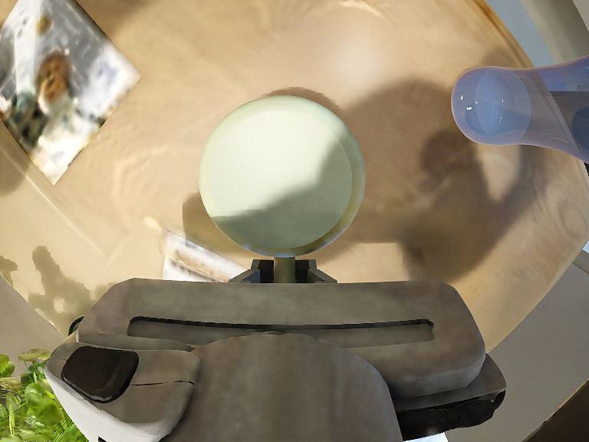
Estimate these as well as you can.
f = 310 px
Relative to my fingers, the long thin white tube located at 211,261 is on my left.
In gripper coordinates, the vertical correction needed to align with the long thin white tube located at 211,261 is 2.5 centimeters down.
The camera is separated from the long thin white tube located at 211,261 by 28.0 centimeters.
